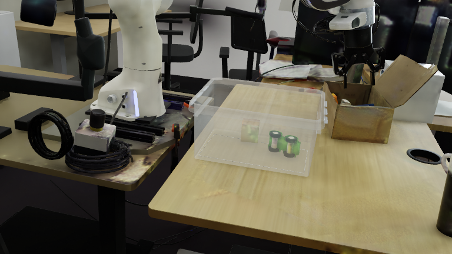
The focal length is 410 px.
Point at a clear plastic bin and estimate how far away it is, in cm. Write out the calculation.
Position in the image: (275, 143)
Endpoints: (193, 114), (320, 134)
Size in pixels = √((320 - 193)² + (134 - 114)²) = 129 px
Physical size ≈ 29.6 cm
Depth = focal length · physical size / size in pixels = 410 · 29.6 / 129 = 94.1 cm
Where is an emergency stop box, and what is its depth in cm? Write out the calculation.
Position in the image: (99, 137)
Endpoints: (75, 132), (115, 132)
Size in pixels = 115 - 75 = 40 px
Physical size ≈ 9.2 cm
Depth = focal length · physical size / size in pixels = 410 · 9.2 / 40 = 94.3 cm
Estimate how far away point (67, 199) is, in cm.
222.8
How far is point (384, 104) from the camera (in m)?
1.207
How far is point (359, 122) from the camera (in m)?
1.153
